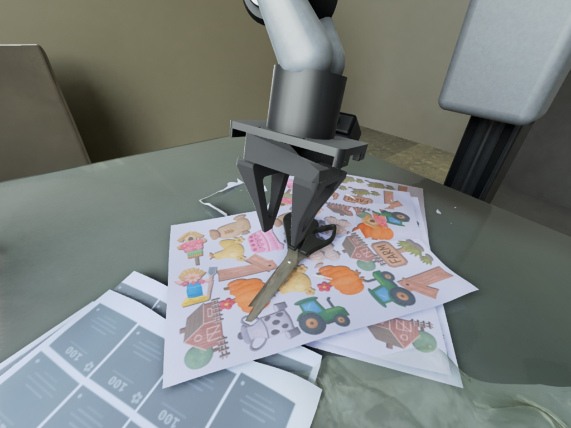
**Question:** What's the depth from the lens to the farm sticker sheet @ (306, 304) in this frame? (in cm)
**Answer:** 25.2cm

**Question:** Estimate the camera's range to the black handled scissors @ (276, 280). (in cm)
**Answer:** 27.3cm

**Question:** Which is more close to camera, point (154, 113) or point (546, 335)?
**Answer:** Point (546, 335)

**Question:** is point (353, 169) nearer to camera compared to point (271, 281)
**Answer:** Nope

